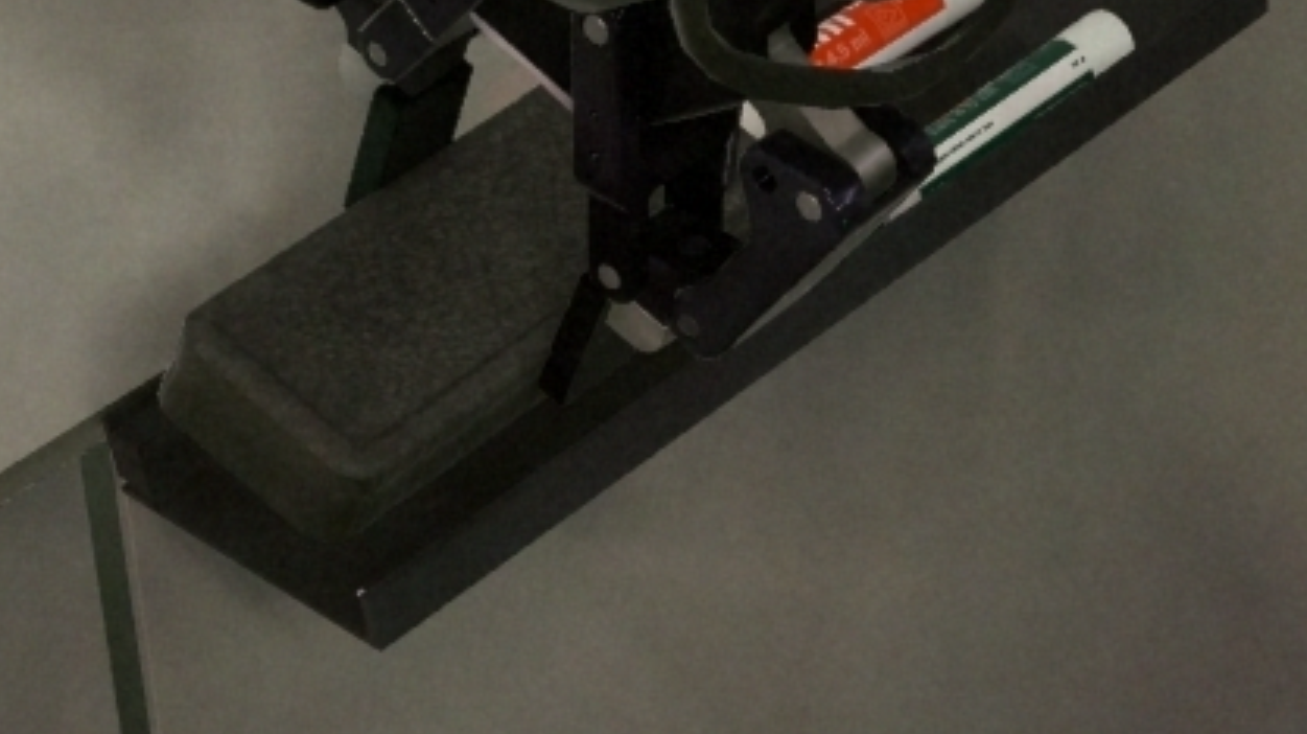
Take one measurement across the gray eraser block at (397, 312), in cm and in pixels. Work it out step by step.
Actual size ≈ 5.2 cm
Edges: (333, 216), (485, 445)
Size in the image = √((485 - 333)² + (445 - 216)²) = 275 px
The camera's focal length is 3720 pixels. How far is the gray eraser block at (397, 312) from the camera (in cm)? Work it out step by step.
Distance = focal length × actual size / size in the image = 3720 × 5.2 / 275 = 70.3 cm
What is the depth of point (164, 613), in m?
0.811
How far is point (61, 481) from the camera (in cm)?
76.8
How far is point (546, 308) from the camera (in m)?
0.711
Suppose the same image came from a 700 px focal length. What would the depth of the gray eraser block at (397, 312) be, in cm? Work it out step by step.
Distance = focal length × actual size / size in the image = 700 × 5.2 / 275 = 13.2 cm
